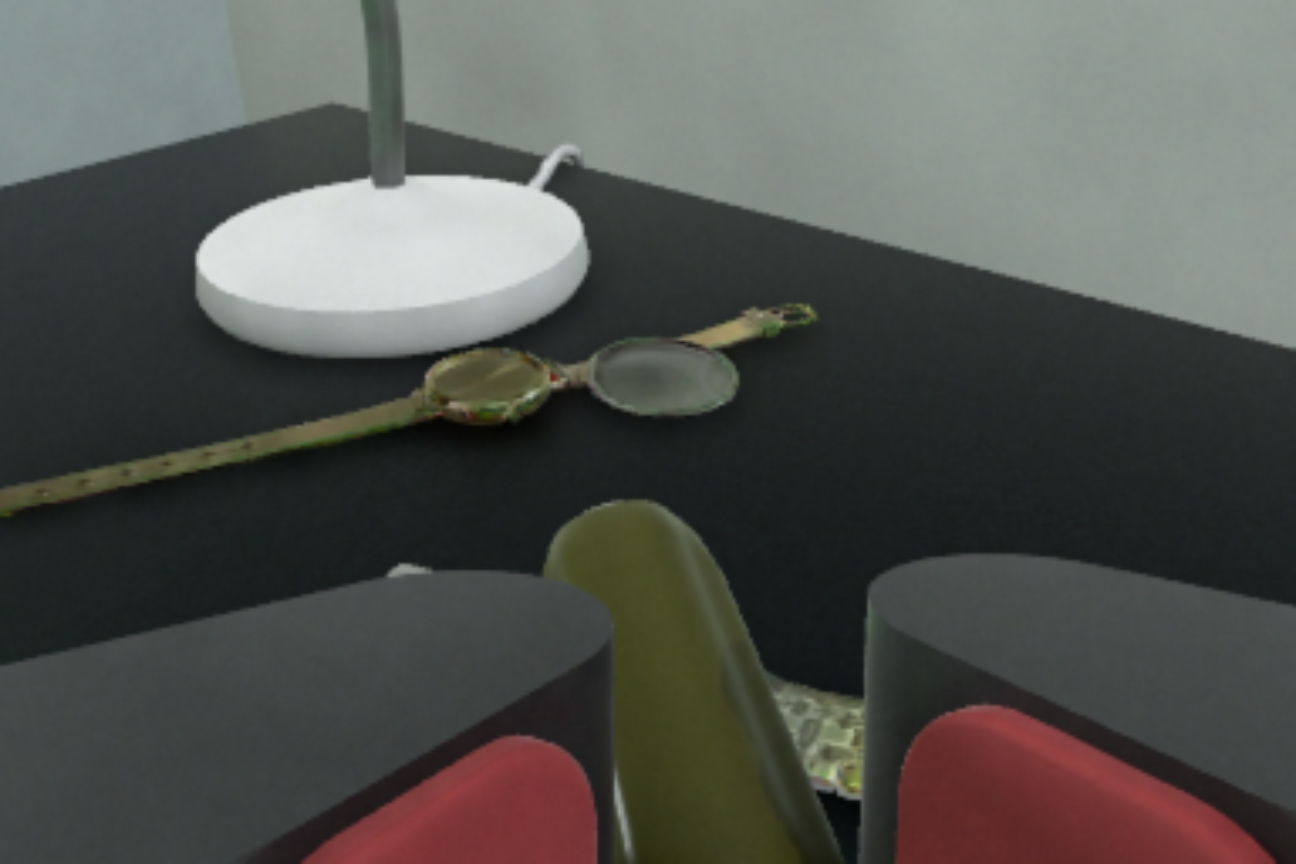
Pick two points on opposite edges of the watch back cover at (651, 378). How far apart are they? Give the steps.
Actual size ≈ 4.0 cm
Edge pixels: (584, 378), (739, 378)
Apparent size = 739 - 584 = 155 px
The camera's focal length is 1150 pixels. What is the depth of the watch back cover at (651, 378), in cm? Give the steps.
Distance = focal length * actual size / apparent size = 1150 * 4.0 / 155 = 29.7 cm
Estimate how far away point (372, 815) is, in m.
0.062
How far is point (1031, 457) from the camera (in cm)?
26.2
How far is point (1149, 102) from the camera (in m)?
0.739
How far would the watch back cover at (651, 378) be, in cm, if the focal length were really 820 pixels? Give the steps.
Distance = focal length * actual size / apparent size = 820 * 4.0 / 155 = 21.2 cm
